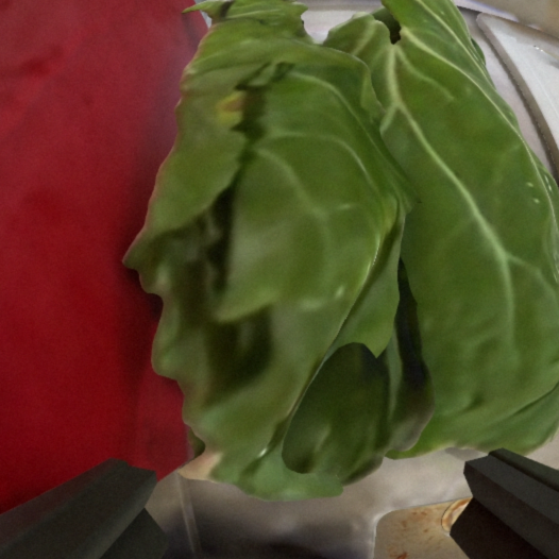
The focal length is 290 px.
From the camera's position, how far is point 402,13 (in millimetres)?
85

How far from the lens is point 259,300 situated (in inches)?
3.00

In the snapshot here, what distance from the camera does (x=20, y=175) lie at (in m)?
0.052

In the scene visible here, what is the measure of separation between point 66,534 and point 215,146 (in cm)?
10.6

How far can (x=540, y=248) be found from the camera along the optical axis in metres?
0.069

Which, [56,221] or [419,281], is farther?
[419,281]

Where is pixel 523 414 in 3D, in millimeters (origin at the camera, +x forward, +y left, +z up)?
(72, -89, -48)

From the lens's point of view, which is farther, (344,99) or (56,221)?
(344,99)

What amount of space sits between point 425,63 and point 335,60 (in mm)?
37

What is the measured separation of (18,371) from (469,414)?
0.139 m

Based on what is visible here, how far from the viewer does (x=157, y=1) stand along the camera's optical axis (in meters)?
0.102

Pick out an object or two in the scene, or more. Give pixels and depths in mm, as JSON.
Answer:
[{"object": "large green cabbage leaf", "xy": [329, 422], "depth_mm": 81}]

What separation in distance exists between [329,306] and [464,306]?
4.9cm

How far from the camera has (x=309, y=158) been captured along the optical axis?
8.1cm

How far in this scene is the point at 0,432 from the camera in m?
0.038

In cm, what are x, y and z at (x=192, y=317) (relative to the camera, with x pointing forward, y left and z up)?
(8.1, 2.5, -1.1)

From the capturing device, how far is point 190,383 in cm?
7.9
